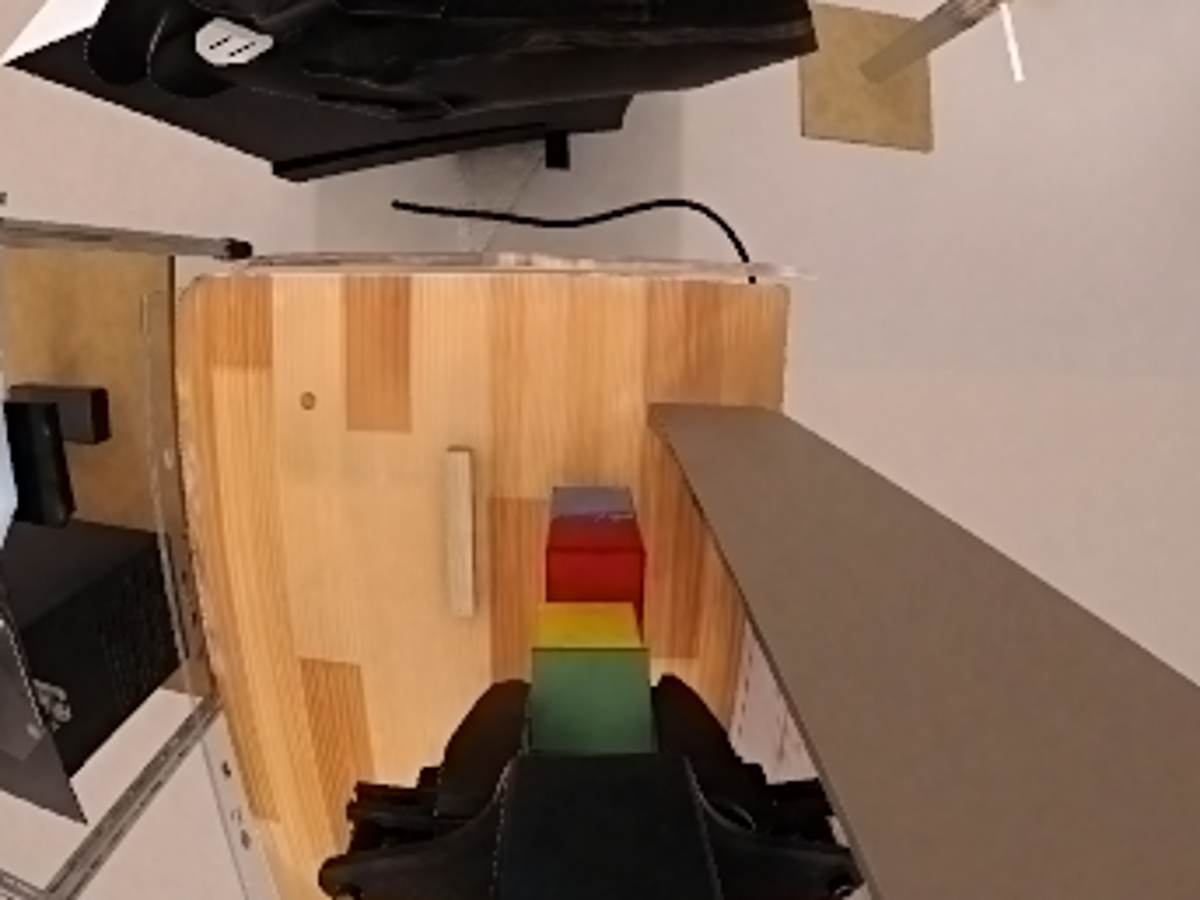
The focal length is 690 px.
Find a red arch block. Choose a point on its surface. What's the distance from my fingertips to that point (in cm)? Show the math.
Where the fingertips would meet: at (589, 713), depth ≈ 16.1 cm
Red arch block: at (575, 562), depth ≈ 19.7 cm
Ahead = object depth − fingertip depth = 19.7 − 16.1 = 3.6 cm
Right of the fingertips ≈ -0.3 cm
Down from the fingertips ≈ -3.1 cm
Total distance = √(ahead² + right² + down²) = √(3.6² + (-0.3)² + (-3.1)²) = 4.8 cm
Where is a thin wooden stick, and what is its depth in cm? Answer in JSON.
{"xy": [463, 576], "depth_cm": 26.5}
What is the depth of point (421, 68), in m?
0.40
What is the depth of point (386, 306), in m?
0.26
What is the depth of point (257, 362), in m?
0.27
